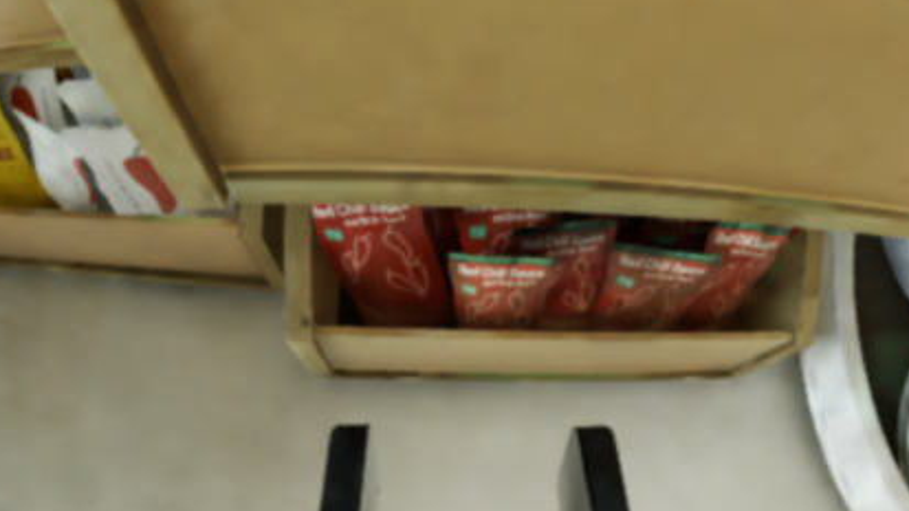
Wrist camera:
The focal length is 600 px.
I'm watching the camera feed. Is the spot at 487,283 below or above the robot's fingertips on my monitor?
In the image, the spot at 487,283 is above the robot's fingertips.
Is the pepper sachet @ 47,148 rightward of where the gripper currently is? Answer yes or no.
no
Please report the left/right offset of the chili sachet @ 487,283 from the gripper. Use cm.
Maybe 0.6 centimetres right.
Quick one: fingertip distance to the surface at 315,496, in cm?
About 10.9 centimetres from the surface at 315,496.
